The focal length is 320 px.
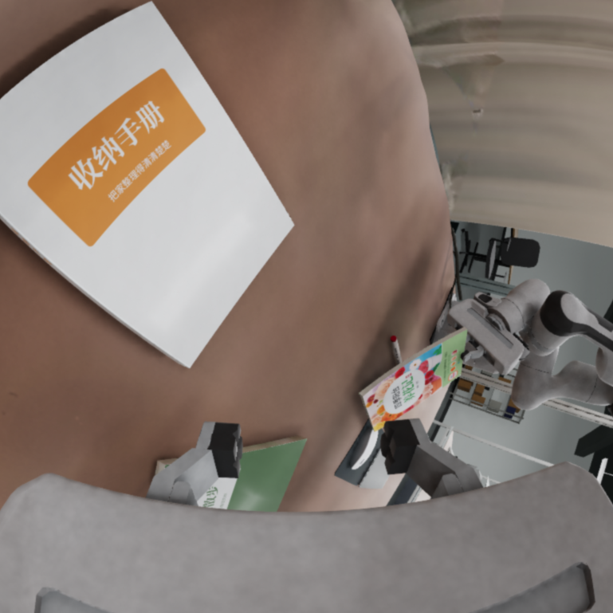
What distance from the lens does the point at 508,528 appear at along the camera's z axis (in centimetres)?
6.1

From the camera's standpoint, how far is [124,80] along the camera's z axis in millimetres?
139

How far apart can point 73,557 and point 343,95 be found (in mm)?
469

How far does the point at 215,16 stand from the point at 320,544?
356 millimetres

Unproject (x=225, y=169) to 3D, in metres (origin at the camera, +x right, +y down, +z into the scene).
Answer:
(-0.061, -0.104, 0.221)

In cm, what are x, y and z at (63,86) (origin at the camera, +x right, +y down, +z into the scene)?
(-13.8, -12.6, 11.1)

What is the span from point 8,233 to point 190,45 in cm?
20.6

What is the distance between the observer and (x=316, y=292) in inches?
15.95

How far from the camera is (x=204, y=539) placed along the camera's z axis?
6.3 cm

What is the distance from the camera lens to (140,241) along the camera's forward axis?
18.6 centimetres

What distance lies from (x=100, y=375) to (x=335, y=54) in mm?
444

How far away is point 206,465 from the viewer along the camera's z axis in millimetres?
102

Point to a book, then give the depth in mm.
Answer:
(396, 394), 596 mm

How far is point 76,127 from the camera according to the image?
5.06 inches

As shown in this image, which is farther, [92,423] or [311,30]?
[311,30]

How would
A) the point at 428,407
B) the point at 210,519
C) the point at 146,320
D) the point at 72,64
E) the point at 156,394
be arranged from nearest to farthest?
the point at 210,519, the point at 72,64, the point at 146,320, the point at 156,394, the point at 428,407

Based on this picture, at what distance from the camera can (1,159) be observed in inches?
3.94

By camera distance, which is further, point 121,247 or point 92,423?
point 92,423
